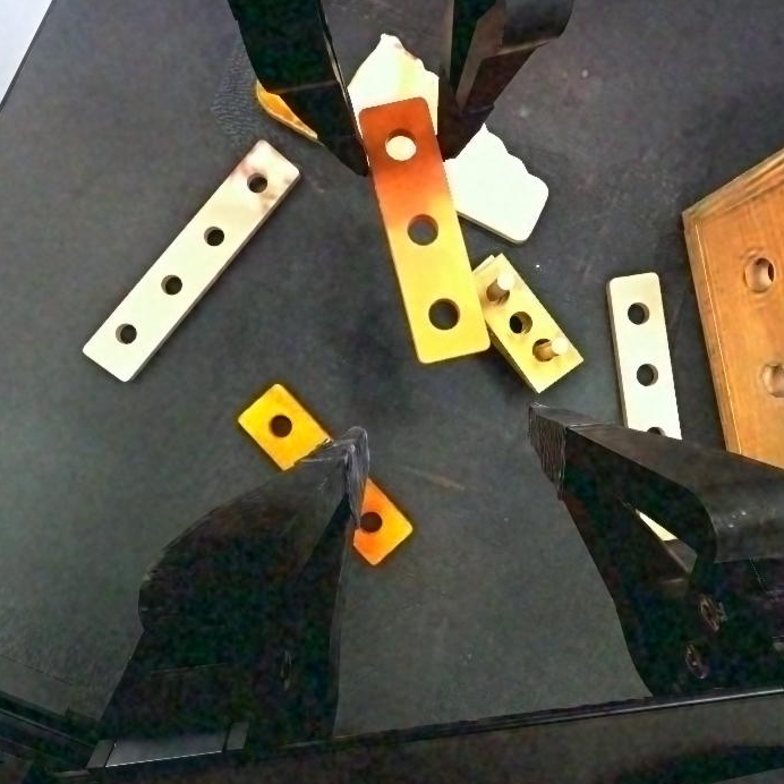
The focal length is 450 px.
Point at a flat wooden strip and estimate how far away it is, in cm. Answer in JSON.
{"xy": [638, 416], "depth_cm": 25.7}
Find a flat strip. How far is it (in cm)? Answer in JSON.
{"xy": [452, 275], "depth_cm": 18.7}
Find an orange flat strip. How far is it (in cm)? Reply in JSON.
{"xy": [309, 431], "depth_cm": 24.7}
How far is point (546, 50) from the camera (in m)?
0.262
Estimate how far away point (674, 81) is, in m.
0.266
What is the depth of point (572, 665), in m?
0.258
